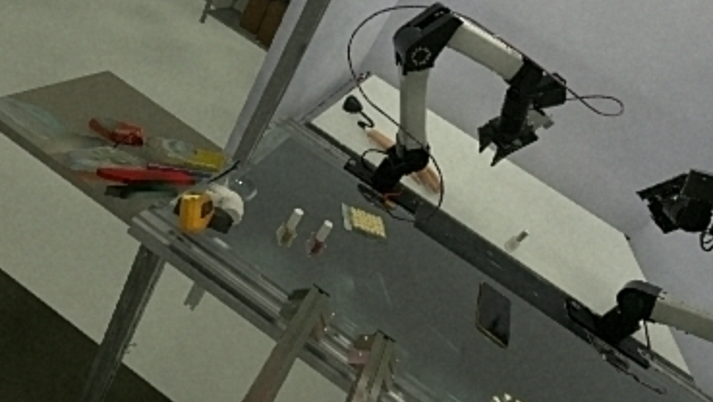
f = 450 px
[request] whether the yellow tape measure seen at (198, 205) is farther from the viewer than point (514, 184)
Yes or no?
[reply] no
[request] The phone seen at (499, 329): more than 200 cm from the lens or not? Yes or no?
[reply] no
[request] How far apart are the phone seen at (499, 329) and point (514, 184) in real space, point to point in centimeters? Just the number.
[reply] 84
